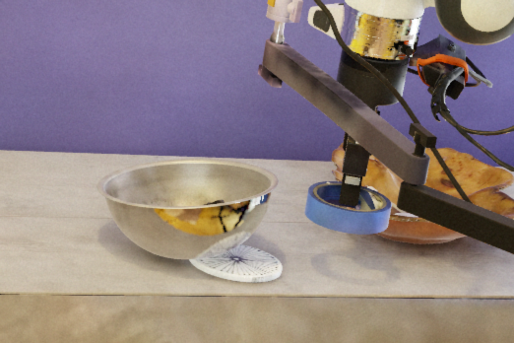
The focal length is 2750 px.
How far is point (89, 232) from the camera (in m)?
3.050
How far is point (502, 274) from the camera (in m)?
3.172
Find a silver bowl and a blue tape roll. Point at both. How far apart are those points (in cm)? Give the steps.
Silver bowl: at (181, 220), depth ≈ 293.0 cm
Blue tape roll: at (318, 201), depth ≈ 301.0 cm
Gap across the image ≈ 14.6 cm
Depth gap = 301.0 - 293.0 = 8.0 cm
Distance = sqrt(gap across the image^2 + depth gap^2) = sqrt(14.6^2 + 8.0^2) = 16.6 cm
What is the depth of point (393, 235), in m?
3.192
